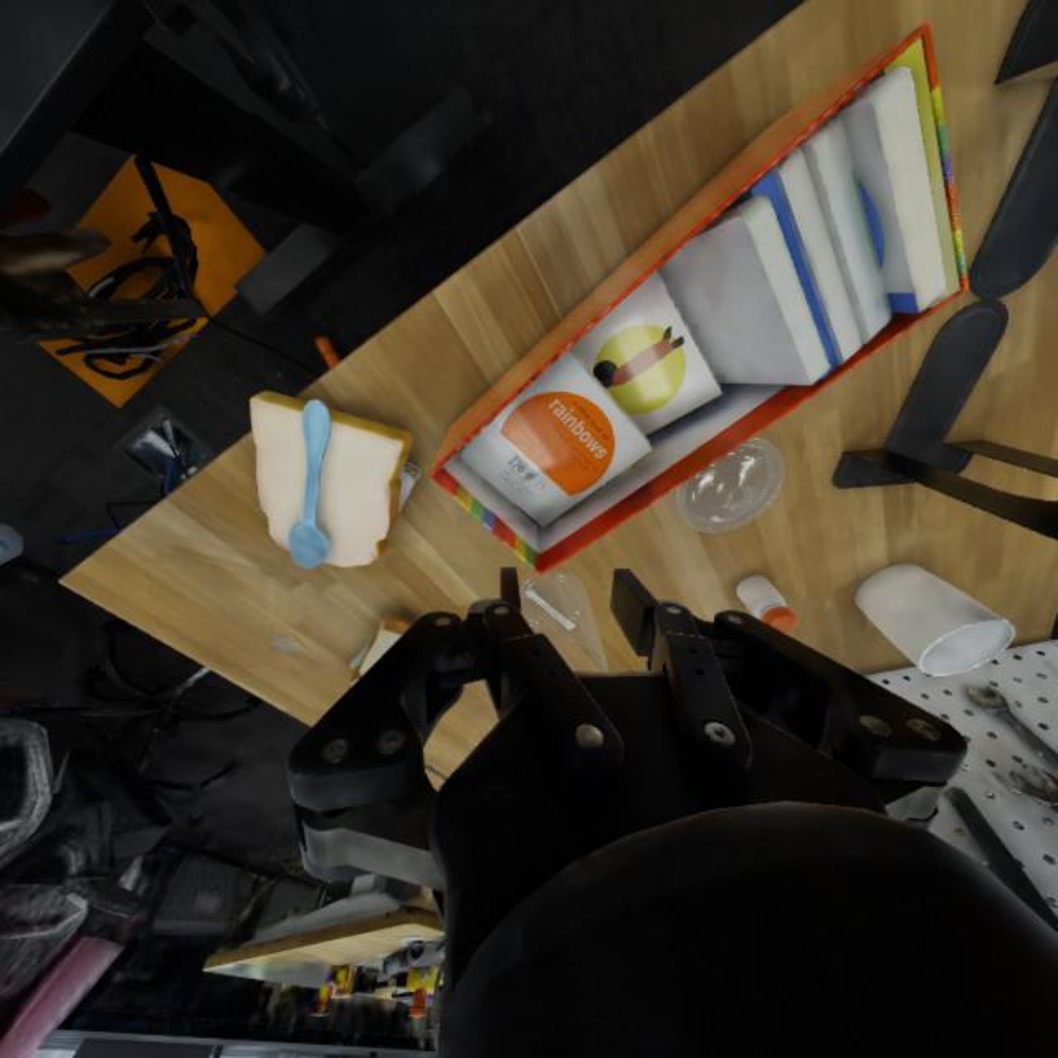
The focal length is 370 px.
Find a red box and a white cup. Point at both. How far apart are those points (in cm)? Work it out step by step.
Red box: pixel (701, 428), depth ≈ 24.7 cm
White cup: pixel (891, 602), depth ≈ 37.3 cm
Offset in the image plane ≈ 28.8 cm
Depth offset = 37.3 - 24.7 = 12.6 cm
Straight-line distance = sqrt(offset in the image plane^2 + depth offset^2) = sqrt(28.8^2 + 12.6^2) = 31.4 cm
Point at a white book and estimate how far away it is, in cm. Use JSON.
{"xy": [728, 262], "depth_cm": 17.4}
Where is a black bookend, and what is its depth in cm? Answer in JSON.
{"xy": [924, 460], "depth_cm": 32.7}
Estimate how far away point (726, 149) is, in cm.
21.6
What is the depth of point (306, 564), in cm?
31.2
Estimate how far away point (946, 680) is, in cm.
46.3
